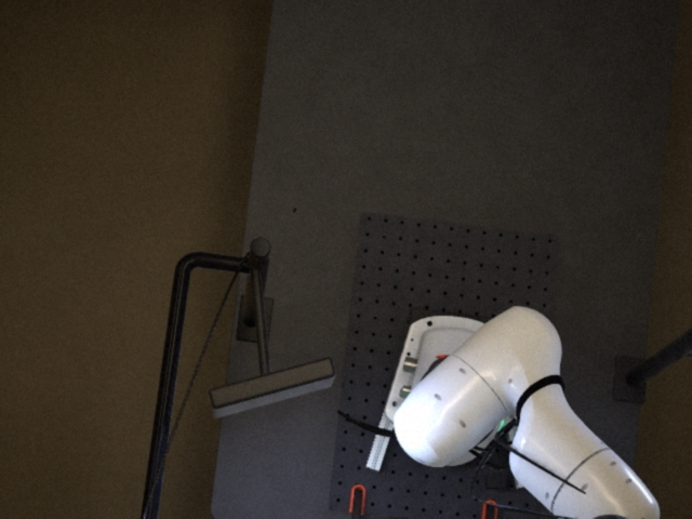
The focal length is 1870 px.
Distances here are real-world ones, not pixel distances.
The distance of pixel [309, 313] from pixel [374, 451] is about 0.24 m.
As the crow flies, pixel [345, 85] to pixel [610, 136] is 0.42 m.
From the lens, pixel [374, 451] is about 2.78 m away.
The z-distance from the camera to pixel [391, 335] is 2.84 m.
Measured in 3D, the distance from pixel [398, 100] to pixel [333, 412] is 0.50 m.
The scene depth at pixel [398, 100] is 2.93 m.
